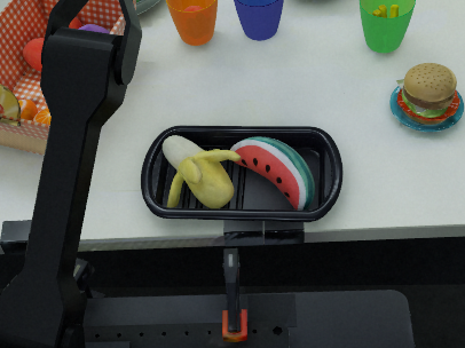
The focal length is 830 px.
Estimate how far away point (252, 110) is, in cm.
116.4
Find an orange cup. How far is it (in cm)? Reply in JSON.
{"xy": [191, 31], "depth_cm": 122.1}
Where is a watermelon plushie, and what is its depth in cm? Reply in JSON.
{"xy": [291, 166], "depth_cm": 103.3}
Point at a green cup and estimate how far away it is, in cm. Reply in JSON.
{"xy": [383, 33], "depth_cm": 116.3}
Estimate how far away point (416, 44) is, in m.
1.214
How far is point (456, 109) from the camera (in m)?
1.099
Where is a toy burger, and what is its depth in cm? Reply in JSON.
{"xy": [423, 88], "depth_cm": 107.1}
